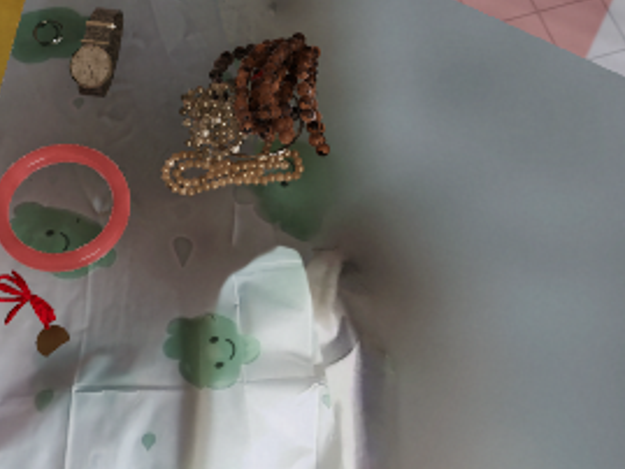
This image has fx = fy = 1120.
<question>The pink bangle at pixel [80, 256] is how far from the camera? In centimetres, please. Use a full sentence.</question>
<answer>Looking through the camera, the pink bangle at pixel [80, 256] is about 66.5 cm away.</answer>
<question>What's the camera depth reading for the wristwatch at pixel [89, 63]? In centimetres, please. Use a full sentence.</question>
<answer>The distance from the camera to the wristwatch at pixel [89, 63] is 69.7 cm.</answer>
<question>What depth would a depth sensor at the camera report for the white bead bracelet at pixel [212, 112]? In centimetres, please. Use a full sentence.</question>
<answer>The distance from the camera to the white bead bracelet at pixel [212, 112] is 68.9 cm.</answer>
